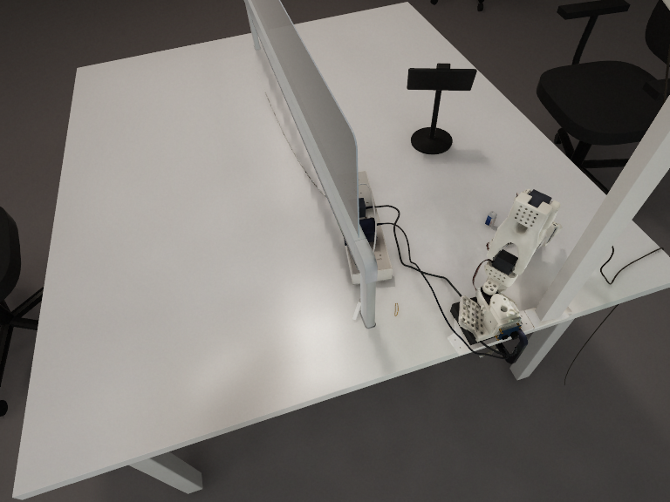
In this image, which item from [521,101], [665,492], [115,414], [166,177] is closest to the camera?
[115,414]

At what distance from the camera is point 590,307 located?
31.90 inches

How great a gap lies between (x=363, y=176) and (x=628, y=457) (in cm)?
121.4

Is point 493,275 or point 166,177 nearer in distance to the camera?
point 493,275

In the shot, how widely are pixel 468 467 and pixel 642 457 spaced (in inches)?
21.23

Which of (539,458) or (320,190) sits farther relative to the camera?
(539,458)

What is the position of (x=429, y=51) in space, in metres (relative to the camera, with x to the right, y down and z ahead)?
(0.321, -0.675, 1.435)

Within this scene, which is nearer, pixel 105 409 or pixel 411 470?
pixel 105 409

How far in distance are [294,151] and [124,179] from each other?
0.456m

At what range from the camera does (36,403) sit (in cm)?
75.8

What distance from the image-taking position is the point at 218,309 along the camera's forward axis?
85.6cm

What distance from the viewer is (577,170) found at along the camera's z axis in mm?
1041

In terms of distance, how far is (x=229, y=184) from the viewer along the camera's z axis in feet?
3.561

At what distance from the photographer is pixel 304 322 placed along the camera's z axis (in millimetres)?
827

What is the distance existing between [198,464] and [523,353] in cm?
111.9

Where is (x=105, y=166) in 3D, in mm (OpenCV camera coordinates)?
(-629, -230, 1159)

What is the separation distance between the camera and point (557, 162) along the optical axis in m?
1.063

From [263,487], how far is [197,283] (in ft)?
2.615

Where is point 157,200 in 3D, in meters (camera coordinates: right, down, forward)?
(-0.446, -0.126, 1.064)

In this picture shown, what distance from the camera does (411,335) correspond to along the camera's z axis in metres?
0.796

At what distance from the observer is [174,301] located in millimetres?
875

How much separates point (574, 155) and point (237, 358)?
1810mm

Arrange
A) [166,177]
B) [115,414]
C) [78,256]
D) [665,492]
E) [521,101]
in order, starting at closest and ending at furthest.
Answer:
[115,414] < [78,256] < [166,177] < [665,492] < [521,101]
